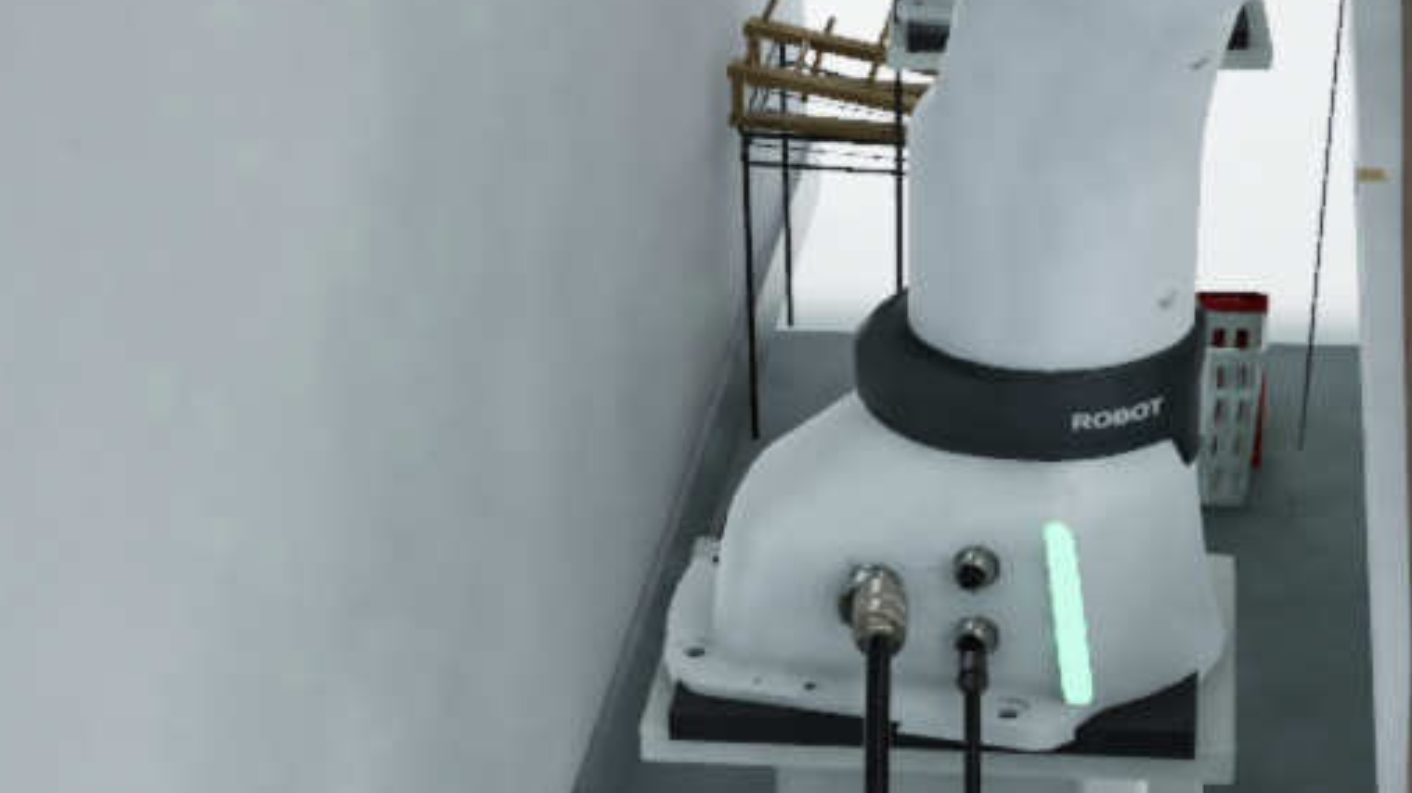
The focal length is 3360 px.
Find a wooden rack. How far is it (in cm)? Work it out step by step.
Pixel: (831, 126)
Edge pixels: (732, 60), (877, 74)
Apparent span = sqrt((877 - 732)^2 + (74 - 60)^2) = 146 px
Real span ≈ 12.3 cm
Depth = focal length * real span / apparent span = 3360 * 12.3 / 146 = 283.1 cm
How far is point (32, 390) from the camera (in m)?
1.250
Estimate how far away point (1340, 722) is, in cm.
252.4
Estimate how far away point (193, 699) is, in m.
1.463
